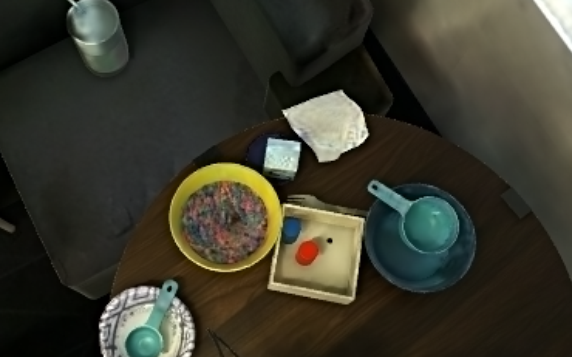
By my estimate, the teal scoop at [143, 348] is 1.062 metres from the camera.
The distance between the lens and the multicoloured granules at [231, 218] is 1.115 metres.
Depth comparison of point [96, 197] and the white napkin at [331, 115]: the farther is point [96, 197].
The distance of point [483, 217] from the yellow bowl at [223, 175] is about 0.441 metres.
